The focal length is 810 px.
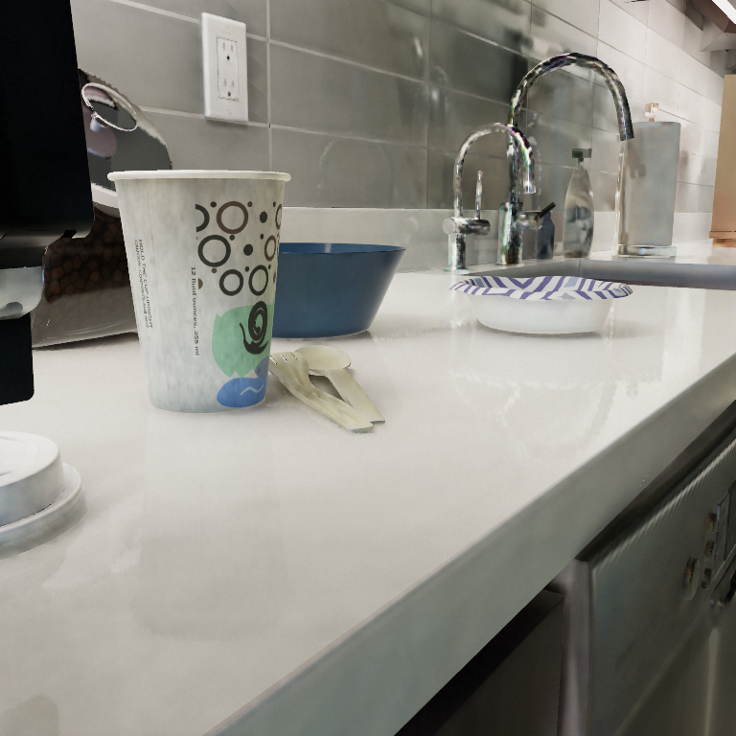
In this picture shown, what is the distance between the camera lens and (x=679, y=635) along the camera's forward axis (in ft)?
1.456

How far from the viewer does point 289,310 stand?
0.600 metres

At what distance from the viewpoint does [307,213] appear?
42.61 inches

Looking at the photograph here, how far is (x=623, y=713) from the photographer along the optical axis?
1.224ft

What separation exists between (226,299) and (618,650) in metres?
0.237

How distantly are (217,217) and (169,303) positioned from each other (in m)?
0.047

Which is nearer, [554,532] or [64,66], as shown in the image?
[64,66]

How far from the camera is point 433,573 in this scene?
22.2 centimetres

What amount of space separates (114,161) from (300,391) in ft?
0.818

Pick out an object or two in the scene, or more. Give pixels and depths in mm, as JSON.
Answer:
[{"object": "paper cup", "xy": [214, 344], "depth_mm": 383}, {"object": "cream fork", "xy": [317, 400], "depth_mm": 408}, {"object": "soap bottle", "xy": [577, 202], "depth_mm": 1732}, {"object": "patterned bowl", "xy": [557, 309], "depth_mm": 626}, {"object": "grey container", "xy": [653, 194], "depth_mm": 1842}]

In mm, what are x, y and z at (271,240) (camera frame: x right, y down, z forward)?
(-47, -62, 392)

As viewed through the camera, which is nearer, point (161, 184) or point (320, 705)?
point (320, 705)

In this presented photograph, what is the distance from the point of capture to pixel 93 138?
1.839 ft

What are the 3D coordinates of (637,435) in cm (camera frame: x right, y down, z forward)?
(12.7, 3.2, 38.2)

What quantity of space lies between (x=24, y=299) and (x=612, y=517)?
0.266 m

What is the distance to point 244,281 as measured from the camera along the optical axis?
0.382m

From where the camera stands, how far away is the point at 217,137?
3.126 ft

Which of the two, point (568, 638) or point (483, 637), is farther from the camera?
point (568, 638)
